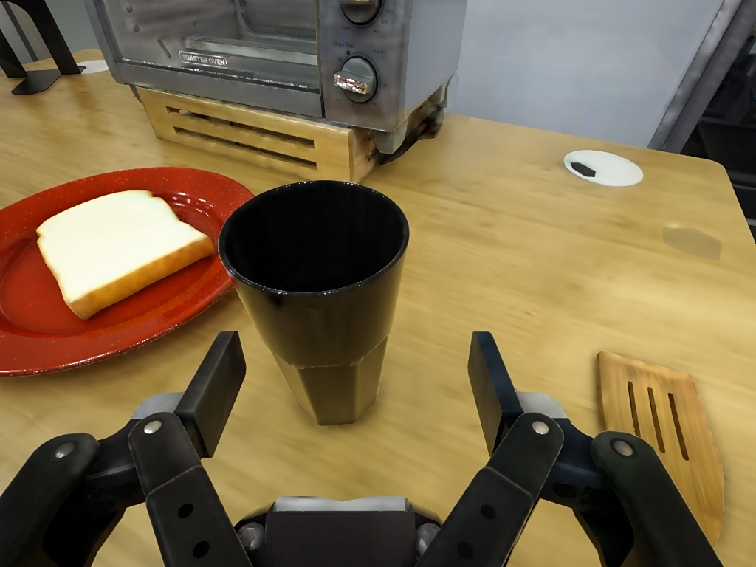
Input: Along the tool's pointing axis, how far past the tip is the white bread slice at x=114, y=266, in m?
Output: about 0.134 m
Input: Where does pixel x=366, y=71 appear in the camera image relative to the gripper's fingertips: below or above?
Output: above
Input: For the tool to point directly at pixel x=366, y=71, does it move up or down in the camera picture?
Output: up
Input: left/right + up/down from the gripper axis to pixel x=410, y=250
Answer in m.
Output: right: 0.039 m, then down: 0.058 m
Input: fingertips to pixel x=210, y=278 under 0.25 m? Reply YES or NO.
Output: YES
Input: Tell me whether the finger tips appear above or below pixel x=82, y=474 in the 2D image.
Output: above
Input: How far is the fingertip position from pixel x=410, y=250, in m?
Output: about 0.204 m
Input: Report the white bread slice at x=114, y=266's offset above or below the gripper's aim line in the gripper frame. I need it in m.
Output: down: 0.043 m
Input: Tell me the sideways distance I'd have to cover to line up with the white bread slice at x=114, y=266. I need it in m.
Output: left: 0.197 m
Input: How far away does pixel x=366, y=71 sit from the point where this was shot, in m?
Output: about 0.329 m
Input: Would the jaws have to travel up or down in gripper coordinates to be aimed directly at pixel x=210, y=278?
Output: down
